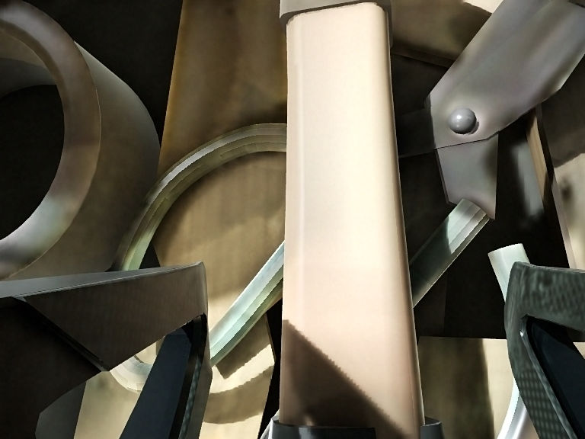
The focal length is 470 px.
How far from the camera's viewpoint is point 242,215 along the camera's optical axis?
163 mm

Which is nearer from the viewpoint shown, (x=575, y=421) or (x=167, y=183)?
(x=575, y=421)

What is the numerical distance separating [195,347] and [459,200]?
8.7 centimetres

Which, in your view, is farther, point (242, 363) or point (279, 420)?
point (242, 363)

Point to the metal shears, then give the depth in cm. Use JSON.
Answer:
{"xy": [465, 138], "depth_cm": 13.7}

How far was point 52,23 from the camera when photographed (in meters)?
0.15

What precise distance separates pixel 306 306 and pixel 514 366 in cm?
4.3

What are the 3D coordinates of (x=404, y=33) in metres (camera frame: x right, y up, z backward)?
(0.042, 0.070, -0.176)

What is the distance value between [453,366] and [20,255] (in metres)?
0.14

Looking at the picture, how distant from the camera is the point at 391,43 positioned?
143mm

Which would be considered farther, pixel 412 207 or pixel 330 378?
pixel 412 207

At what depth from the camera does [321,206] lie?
0.368 ft

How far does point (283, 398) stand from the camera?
4.02 inches

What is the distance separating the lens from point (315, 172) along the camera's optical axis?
115mm

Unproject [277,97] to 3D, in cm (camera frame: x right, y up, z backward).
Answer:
(-0.5, 4.4, -16.7)

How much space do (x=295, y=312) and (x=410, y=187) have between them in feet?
0.24

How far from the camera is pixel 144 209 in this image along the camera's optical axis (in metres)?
0.16

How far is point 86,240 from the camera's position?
163 millimetres
